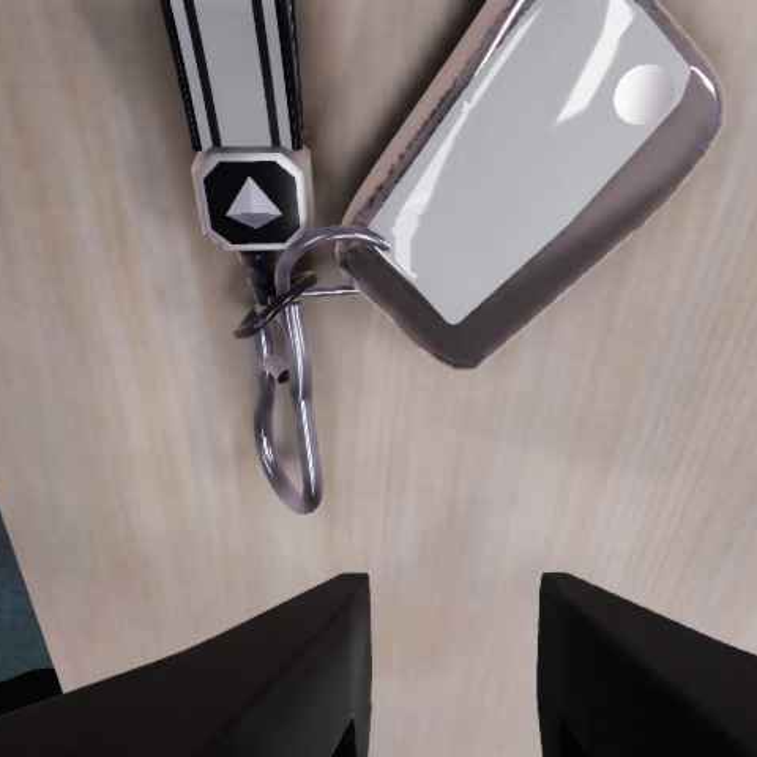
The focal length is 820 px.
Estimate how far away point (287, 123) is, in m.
0.122
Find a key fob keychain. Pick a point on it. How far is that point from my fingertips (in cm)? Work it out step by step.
Where the fingertips would meet: at (454, 633), depth: about 8.2 cm
Key fob keychain: at (477, 242), depth: about 13.0 cm
Ahead = object depth - fingertip depth = 13.0 - 8.2 = 4.8 cm
Right of the fingertips: about 0.4 cm
Down from the fingertips: about -4.7 cm
Distance = sqrt(ahead^2 + right^2 + down^2) = sqrt(4.8^2 + 0.4^2 + (-4.7)^2) = 6.7 cm
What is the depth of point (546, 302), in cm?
14.1
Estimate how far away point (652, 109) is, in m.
0.119
